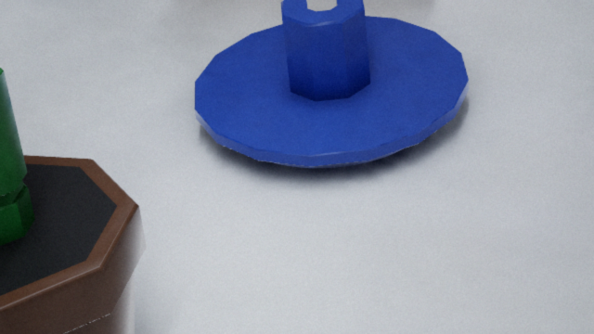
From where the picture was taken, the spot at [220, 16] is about 49.0 cm away.
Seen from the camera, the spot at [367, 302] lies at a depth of 36.8 cm.
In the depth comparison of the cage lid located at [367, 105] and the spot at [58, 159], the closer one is the spot at [58, 159].
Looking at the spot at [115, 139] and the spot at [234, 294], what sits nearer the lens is the spot at [234, 294].
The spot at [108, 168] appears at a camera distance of 42.6 cm.
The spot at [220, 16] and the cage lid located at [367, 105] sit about 8.5 cm from each other.
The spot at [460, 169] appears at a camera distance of 40.9 cm.
